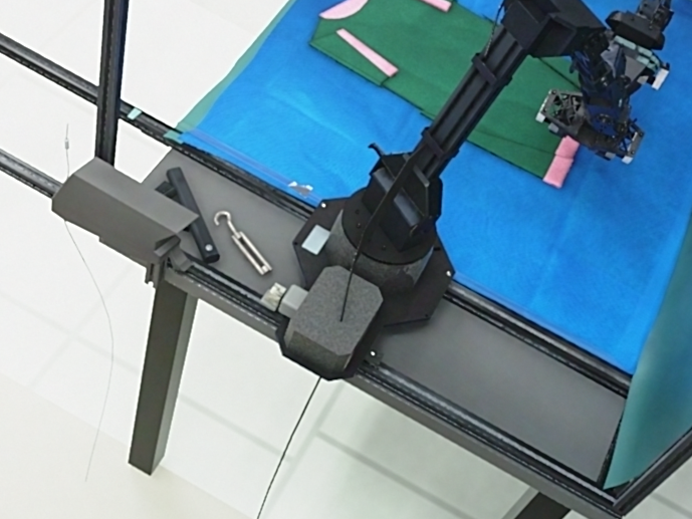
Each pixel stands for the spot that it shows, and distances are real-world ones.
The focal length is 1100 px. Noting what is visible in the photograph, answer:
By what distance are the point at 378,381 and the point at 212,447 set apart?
790 mm

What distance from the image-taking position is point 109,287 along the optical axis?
7.310 ft

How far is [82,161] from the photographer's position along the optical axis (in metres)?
2.394

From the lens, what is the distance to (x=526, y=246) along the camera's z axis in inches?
61.55

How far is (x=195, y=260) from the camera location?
1.399 meters

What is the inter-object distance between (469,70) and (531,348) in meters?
0.429

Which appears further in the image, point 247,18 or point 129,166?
point 247,18

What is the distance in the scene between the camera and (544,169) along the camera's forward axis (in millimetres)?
1647

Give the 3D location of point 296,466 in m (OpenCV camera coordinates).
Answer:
(-0.094, 0.395, 2.096)

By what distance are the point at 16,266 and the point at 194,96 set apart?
2.034 ft

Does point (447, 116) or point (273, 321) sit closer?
point (447, 116)

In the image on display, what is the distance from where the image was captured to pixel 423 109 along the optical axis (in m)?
1.667

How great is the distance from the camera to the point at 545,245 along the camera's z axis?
1572mm

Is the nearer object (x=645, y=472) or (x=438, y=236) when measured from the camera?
(x=645, y=472)

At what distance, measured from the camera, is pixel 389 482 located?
2121 millimetres

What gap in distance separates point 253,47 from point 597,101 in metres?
0.541

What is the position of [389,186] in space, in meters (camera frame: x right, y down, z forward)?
(0.053, -0.089, 1.335)
